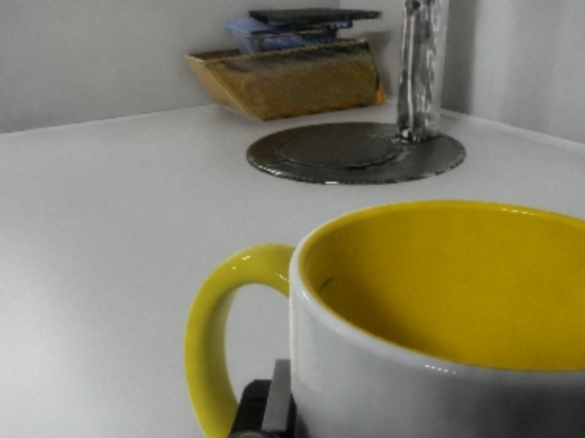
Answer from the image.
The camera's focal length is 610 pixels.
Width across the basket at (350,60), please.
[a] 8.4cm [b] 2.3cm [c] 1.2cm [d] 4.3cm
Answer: [a]
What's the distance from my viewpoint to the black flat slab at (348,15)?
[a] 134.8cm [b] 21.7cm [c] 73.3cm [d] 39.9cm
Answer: [c]
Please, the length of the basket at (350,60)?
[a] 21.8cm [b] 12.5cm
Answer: [a]
